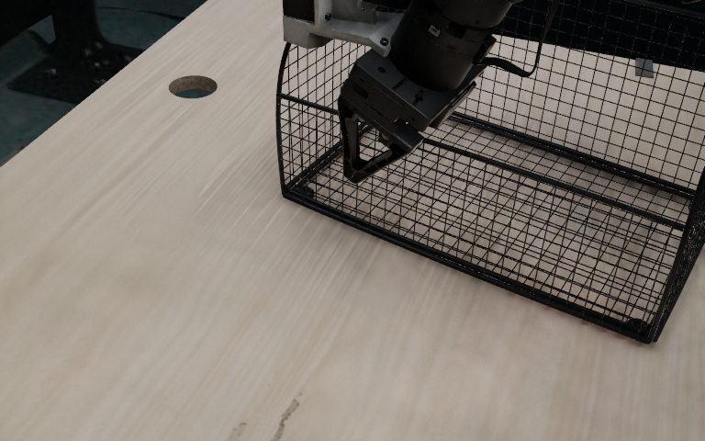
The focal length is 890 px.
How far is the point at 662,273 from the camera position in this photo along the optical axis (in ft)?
2.228

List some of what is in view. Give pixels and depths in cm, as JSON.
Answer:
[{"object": "black wire basket", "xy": [633, 327], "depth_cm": 62.7}]

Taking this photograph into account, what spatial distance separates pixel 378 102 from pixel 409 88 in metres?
0.023

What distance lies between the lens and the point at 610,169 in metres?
0.796

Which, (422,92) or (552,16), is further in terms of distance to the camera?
(422,92)

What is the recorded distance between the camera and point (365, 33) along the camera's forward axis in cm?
60.2

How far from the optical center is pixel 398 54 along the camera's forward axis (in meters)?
0.589

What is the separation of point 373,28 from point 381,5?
1.7 centimetres

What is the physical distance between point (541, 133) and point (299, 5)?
0.303 m

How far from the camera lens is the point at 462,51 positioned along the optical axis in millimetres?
571

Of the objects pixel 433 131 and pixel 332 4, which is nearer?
pixel 332 4

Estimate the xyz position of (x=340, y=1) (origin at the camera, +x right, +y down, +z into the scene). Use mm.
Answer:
(-9, -153, 618)

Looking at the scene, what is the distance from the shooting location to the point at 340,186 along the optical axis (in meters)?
0.754

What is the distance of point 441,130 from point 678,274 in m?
0.280

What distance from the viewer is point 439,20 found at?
1.828 ft

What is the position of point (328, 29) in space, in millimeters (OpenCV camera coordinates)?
(-17, -132, 614)

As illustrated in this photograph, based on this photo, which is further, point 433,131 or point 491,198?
point 433,131

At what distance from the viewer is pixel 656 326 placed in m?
0.612
